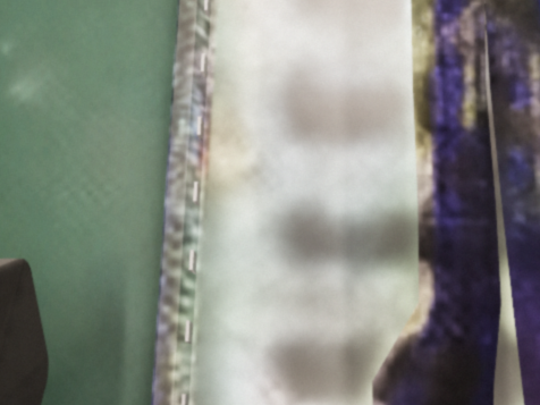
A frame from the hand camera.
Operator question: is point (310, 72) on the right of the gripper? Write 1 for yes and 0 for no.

0

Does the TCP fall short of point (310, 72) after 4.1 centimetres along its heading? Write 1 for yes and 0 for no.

1

